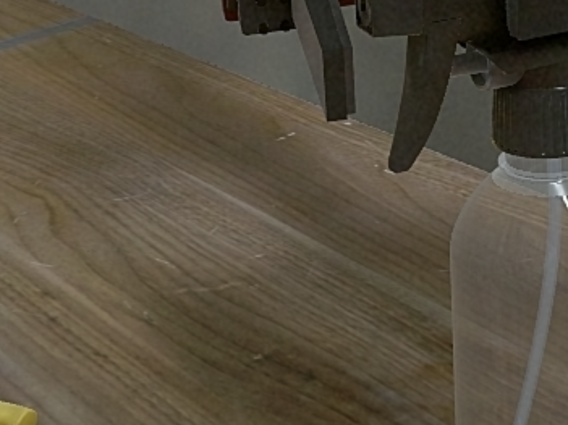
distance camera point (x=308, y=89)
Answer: Looks like 1475 mm.
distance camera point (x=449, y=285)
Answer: Looks like 623 mm.
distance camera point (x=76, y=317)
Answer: Looks like 637 mm.
